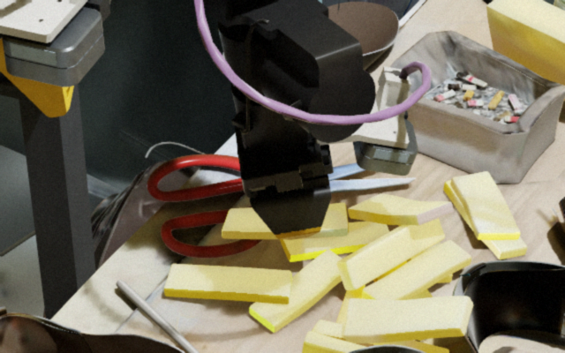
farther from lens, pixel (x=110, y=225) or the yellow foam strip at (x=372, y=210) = Pixel (x=110, y=225)
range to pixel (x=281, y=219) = 4 feet
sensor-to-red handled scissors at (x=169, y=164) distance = 5 feet
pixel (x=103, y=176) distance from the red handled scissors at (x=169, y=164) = 3 feet
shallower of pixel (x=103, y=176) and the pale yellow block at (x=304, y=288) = The pale yellow block at (x=304, y=288)
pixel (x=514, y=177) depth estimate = 5 feet
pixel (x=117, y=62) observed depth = 7 feet
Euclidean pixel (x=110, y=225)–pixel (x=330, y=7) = 2 feet
